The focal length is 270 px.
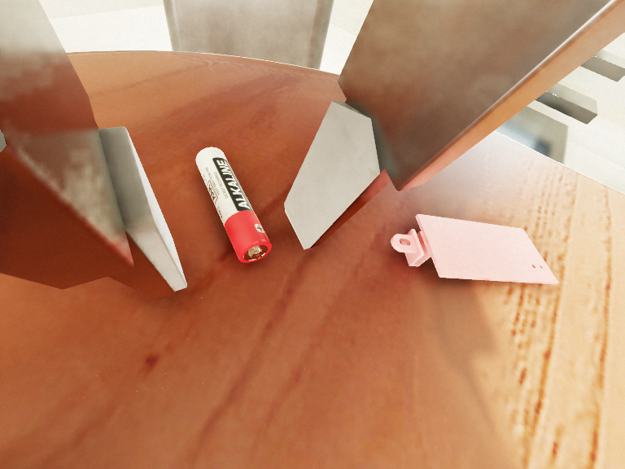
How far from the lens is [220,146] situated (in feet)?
0.364

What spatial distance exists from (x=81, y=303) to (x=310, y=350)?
0.059 metres

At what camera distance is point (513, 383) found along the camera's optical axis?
78 mm

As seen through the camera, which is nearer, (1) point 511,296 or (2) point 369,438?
(2) point 369,438

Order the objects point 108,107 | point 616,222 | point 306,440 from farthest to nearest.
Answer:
point 616,222 > point 108,107 > point 306,440

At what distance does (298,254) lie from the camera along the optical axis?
88mm

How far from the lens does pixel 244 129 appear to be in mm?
121

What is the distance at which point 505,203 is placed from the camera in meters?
0.128

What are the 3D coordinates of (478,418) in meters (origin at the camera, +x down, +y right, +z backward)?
(0.048, 0.043, -0.070)

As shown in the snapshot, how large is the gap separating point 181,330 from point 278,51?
0.298m

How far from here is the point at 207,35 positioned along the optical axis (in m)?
0.268

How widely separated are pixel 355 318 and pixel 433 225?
0.150 ft

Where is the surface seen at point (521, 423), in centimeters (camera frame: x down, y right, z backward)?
(5.0, 5.5, -7.2)

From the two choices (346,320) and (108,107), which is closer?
(346,320)

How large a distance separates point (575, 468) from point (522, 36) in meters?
0.100

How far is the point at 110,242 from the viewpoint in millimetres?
23

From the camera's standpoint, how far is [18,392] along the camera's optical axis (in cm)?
5.6

